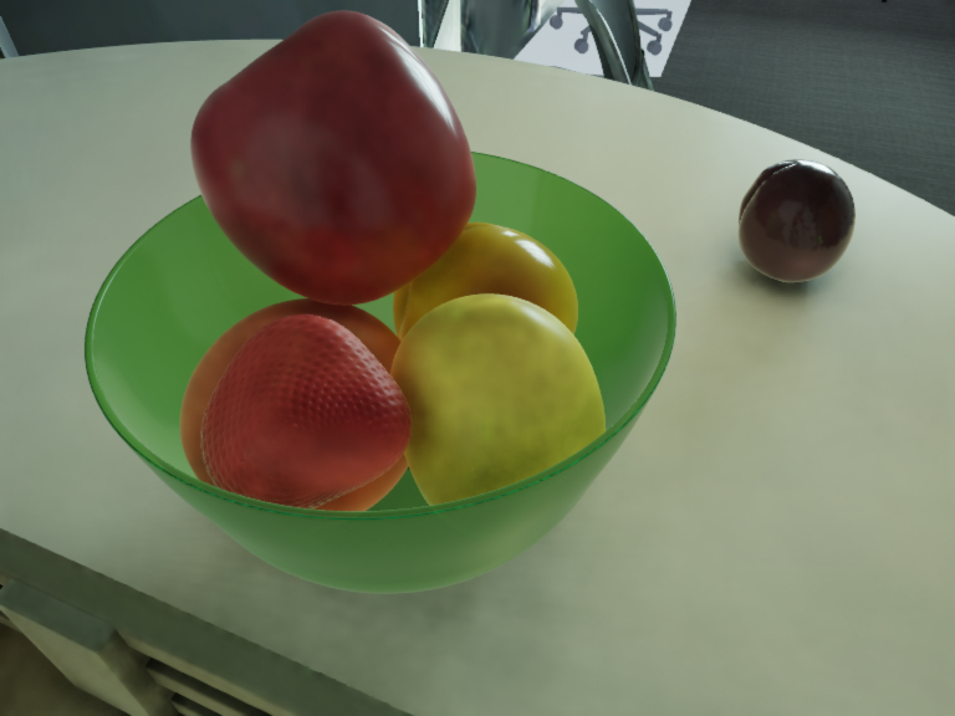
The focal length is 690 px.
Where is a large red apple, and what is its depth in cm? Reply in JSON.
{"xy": [317, 156], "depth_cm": 16.6}
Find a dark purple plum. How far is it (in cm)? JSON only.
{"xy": [784, 221], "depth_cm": 30.2}
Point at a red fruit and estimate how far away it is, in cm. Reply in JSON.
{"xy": [311, 385], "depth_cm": 13.9}
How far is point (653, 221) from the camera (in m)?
0.368
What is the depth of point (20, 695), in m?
0.185
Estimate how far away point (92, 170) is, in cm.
40.0
